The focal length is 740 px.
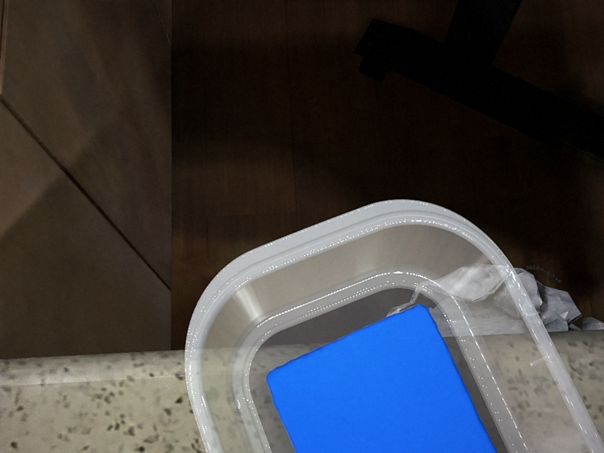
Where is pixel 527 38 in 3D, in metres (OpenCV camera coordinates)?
(0.408, -0.339, 1.336)

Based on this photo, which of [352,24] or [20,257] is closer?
[20,257]

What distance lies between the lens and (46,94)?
0.580 m

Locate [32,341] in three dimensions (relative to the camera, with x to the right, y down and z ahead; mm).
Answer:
(-191, 82, 524)

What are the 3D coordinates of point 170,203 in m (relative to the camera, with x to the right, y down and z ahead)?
(-0.201, -0.036, 1.135)

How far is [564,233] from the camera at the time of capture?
1231 millimetres

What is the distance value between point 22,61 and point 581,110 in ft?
3.141

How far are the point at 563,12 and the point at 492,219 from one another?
0.426 metres

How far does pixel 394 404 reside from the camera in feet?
0.975

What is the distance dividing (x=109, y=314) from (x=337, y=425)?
19.32 inches

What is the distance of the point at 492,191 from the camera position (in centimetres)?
125.3

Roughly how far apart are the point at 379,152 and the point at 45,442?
1.015m

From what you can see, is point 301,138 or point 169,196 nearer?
point 169,196

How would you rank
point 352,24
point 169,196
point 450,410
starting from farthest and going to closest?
point 352,24 > point 169,196 > point 450,410

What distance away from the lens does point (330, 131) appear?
1.288 metres

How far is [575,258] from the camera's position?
1.219m

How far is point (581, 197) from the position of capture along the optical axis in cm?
124.9

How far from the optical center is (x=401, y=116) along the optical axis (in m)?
1.295

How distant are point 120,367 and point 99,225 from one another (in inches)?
16.41

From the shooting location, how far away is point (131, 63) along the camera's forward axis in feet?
2.964

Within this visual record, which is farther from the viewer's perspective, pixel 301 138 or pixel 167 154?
pixel 301 138

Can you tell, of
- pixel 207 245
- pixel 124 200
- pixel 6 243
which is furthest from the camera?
pixel 207 245

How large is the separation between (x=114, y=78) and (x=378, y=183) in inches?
22.43
